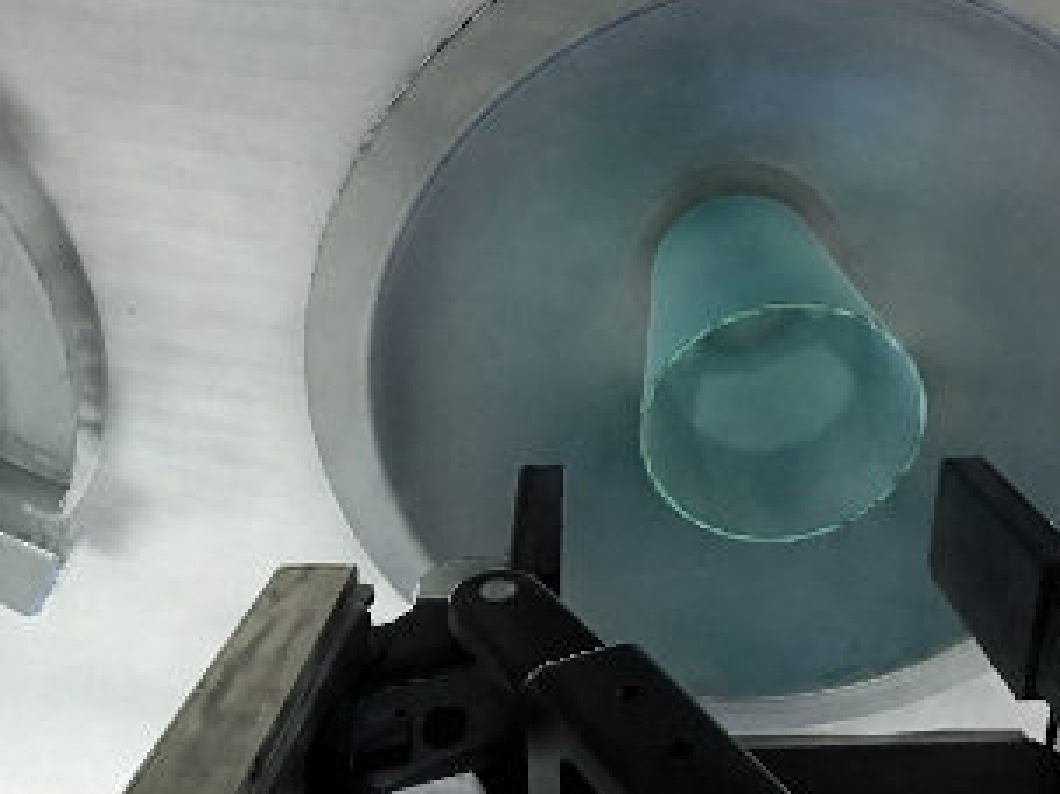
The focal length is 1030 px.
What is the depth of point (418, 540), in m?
0.197
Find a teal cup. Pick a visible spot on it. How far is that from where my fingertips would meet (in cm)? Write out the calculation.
Where the fingertips would meet: at (741, 500), depth ≈ 17.4 cm
Teal cup: at (729, 341), depth ≈ 24.1 cm
Ahead = object depth - fingertip depth = 24.1 - 17.4 = 6.7 cm
Right of the fingertips ≈ 0.7 cm
Down from the fingertips ≈ -3.4 cm
Straight-line distance = sqrt(ahead^2 + right^2 + down^2) = sqrt(6.7^2 + 0.7^2 + (-3.4)^2) = 7.5 cm
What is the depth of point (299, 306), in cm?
17.4
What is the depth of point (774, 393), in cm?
22.4
